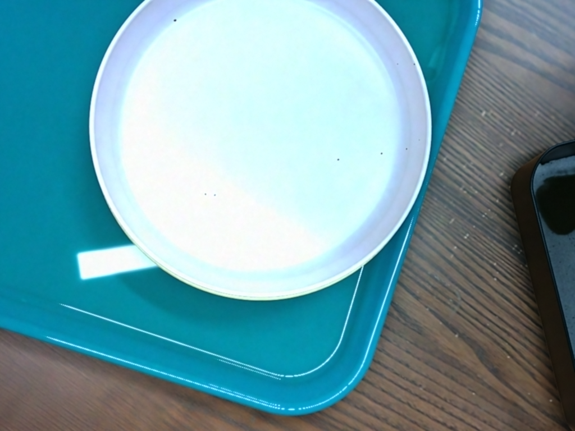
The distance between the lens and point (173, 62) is 0.34 m.
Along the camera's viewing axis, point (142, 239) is 0.33 m out.
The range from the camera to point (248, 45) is 0.34 m.
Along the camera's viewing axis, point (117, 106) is 0.34 m out.
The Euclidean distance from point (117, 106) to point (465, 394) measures 0.27 m.
